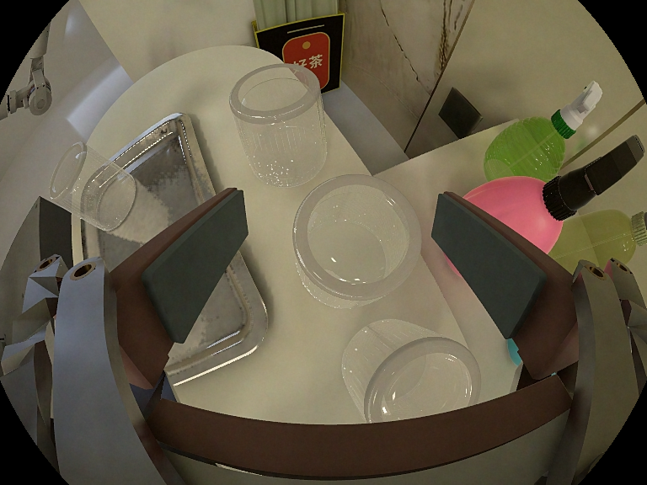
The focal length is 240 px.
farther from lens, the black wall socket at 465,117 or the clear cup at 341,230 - the black wall socket
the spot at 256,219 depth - 8.7 in
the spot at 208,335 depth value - 7.6 in
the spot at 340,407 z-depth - 7.0 in
